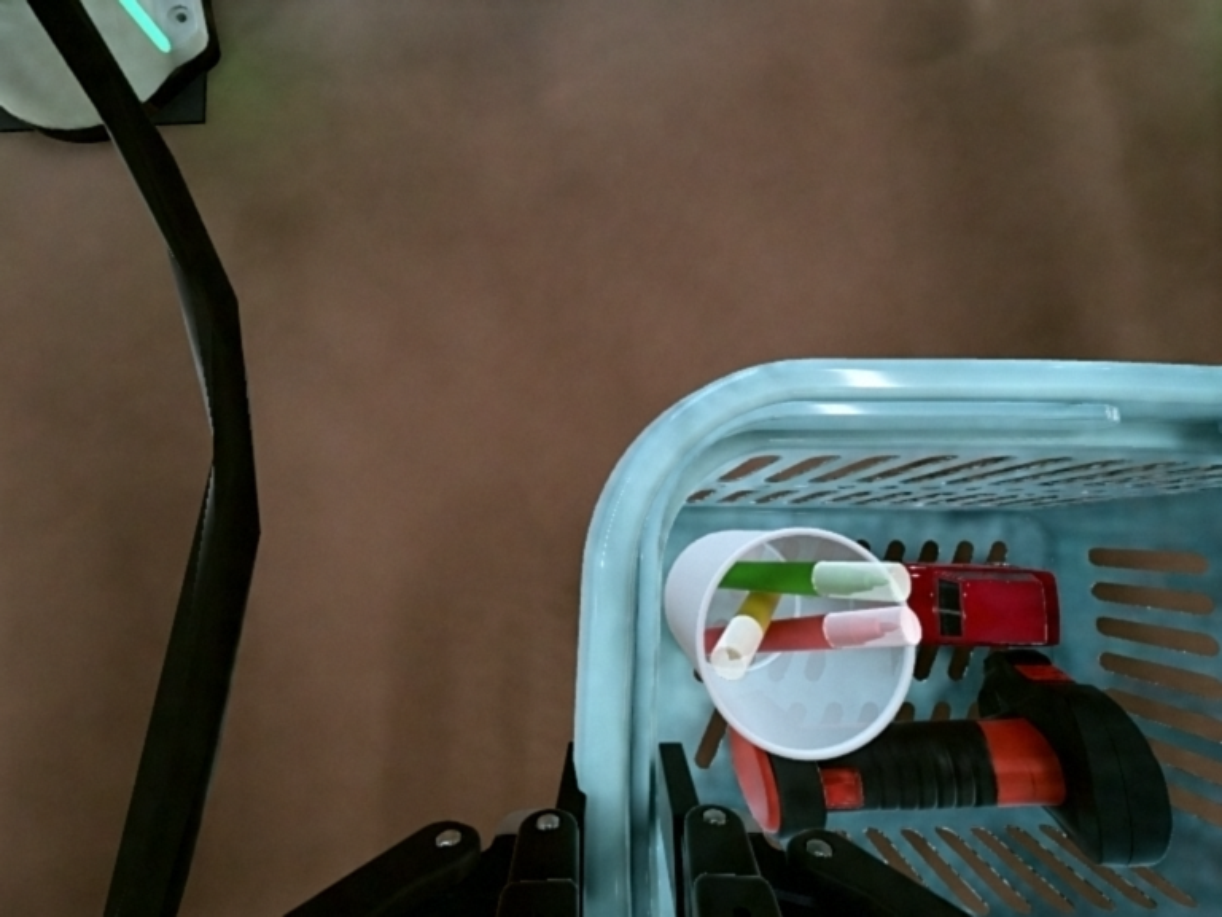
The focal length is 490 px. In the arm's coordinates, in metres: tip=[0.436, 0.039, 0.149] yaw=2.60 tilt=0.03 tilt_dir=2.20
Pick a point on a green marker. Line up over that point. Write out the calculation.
Green marker: at (863, 573)
Where the gripper would land: (608, 628)
Offset right in the picture ≈ 0.094 m
Offset up in the picture ≈ 0.053 m
Picture right, in the arm's axes = (cos(yaw), sin(yaw)) = (cos(2.60), sin(2.60)) = (-0.857, 0.516)
Picture up, in the arm's axes = (-sin(yaw), cos(yaw)) = (-0.516, -0.857)
Move = offset right × picture right + offset up × picture up = 0.094 × (-0.857, 0.516) + 0.053 × (-0.516, -0.857) = (-0.108, 0.003) m
Goal = tip + move = (0.436, 0.039) + (-0.108, 0.003) = (0.328, 0.042) m
Length of the move = √((-0.108)² + 0.003²) = 0.108 m
Lined up before moving (within 0.02 m)? 0.108 ≥ 0.02, so no
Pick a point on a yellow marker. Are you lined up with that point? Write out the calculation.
Yellow marker: at (753, 608)
Where the gripper would land: (608, 628)
Offset right in the picture ≈ 0.063 m
Offset up in the picture ≈ 0.033 m
Picture right, in the arm's axes = (cos(yaw), sin(yaw)) = (cos(2.60), sin(2.60)) = (-0.857, 0.516)
Picture up, in the arm's axes = (-sin(yaw), cos(yaw)) = (-0.516, -0.857)
Move = offset right × picture right + offset up × picture up = 0.063 × (-0.857, 0.516) + 0.033 × (-0.516, -0.857) = (-0.071, 0.004) m
Goal = tip + move = (0.436, 0.039) + (-0.071, 0.004) = (0.365, 0.043) m
Length of the move = √((-0.071)² + 0.004²) = 0.071 m
Lined up (within 0.02 m)? 0.071 ≥ 0.02, so no
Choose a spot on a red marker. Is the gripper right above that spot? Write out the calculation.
Red marker: at (778, 639)
Where the gripper would land: (608, 628)
Offset right in the picture ≈ 0.076 m
Offset up in the picture ≈ 0.019 m (as if seen from straight overhead; perspective puts the point's pixel below the landing spot)
Picture right, in the arm's axes = (cos(yaw), sin(yaw)) = (cos(2.60), sin(2.60)) = (-0.857, 0.516)
Picture up, in the arm's axes = (-sin(yaw), cos(yaw)) = (-0.516, -0.857)
Move = offset right × picture right + offset up × picture up = 0.076 × (-0.857, 0.516) + 0.019 × (-0.516, -0.857) = (-0.075, 0.023) m
Goal = tip + move = (0.436, 0.039) + (-0.075, 0.023) = (0.361, 0.062) m
Length of the move = √((-0.075)² + 0.023²) = 0.078 m
Lined up (within 0.02 m)? 0.078 ≥ 0.02, so no
